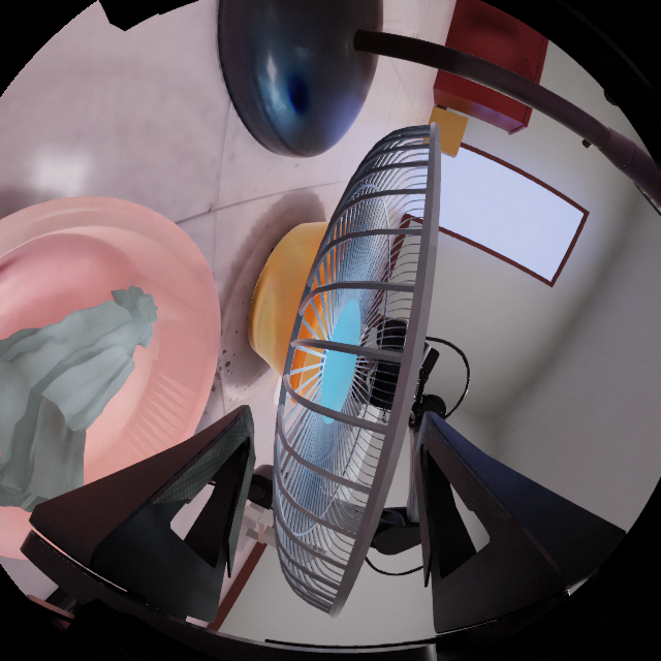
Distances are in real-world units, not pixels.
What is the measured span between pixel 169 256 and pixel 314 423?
5.74 inches

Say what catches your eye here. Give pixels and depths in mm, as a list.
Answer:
- wire fan guard (348, 313): 209 mm

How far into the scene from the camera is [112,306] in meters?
0.150

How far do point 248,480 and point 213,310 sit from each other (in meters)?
0.165

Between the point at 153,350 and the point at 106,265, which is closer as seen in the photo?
the point at 106,265

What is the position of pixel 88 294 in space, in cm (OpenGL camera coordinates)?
(-19.1, 2.8, -16.0)

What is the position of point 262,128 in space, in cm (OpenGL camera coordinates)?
(-7.5, 22.3, -24.6)

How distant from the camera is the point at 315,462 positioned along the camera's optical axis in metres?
0.179

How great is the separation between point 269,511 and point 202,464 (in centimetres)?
132.2

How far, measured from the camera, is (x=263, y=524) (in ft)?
3.354

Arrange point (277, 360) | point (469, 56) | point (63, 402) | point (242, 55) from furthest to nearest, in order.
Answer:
point (277, 360), point (469, 56), point (242, 55), point (63, 402)

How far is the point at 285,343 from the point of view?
1.403ft

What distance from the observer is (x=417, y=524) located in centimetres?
40.1

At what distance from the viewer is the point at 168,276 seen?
19.0 centimetres

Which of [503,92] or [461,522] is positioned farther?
[503,92]

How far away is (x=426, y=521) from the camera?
2.86 inches

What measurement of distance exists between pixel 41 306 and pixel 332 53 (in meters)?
0.377

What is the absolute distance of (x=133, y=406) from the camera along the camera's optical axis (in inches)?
9.49
